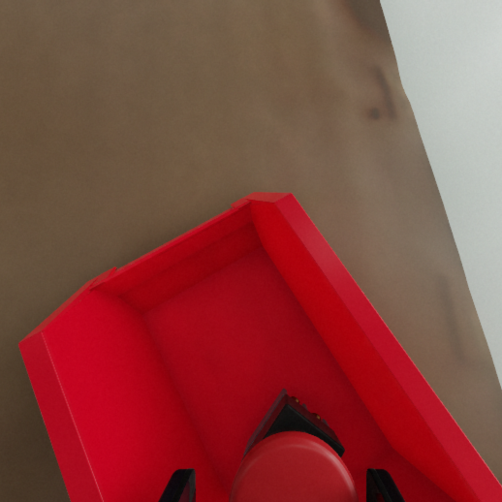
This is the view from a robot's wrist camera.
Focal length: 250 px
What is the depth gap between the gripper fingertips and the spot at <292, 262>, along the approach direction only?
Approx. 3.8 centimeters.
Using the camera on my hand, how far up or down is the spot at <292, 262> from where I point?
Up: 7.9 centimeters.
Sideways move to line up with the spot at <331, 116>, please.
Right: 4.3 centimeters.
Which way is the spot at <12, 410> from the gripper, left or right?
Left.
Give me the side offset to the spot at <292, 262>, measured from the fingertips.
Right: 0.6 centimeters.
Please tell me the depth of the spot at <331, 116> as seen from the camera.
Approx. 20.1 centimeters.
